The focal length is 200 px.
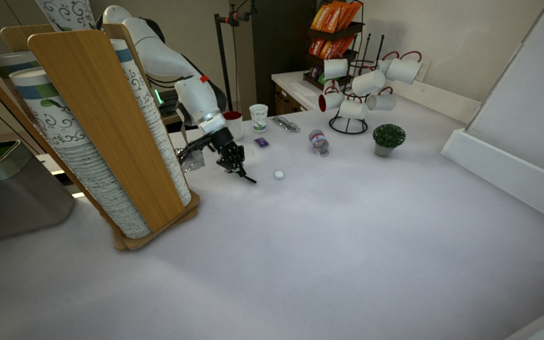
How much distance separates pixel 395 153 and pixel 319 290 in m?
0.649

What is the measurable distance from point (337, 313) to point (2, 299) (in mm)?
722

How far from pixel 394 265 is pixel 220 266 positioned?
417 mm

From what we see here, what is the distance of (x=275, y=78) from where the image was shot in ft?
5.551

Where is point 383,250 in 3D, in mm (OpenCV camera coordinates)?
(282, 204, 519)

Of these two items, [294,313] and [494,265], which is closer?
[294,313]

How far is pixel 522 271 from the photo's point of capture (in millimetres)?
474

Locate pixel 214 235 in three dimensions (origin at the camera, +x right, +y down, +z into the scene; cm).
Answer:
(-15.7, 17.9, 56.0)

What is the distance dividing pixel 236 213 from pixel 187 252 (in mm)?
164

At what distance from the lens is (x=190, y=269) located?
1.610 ft

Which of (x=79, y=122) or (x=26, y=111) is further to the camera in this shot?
(x=26, y=111)

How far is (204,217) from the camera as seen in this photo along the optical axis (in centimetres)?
60.7

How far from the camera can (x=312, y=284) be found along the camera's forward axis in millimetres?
460

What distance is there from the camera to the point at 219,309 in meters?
0.425

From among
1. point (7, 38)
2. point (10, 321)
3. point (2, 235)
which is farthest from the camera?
point (2, 235)

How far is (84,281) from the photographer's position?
47.2cm

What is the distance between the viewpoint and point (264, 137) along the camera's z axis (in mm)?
956
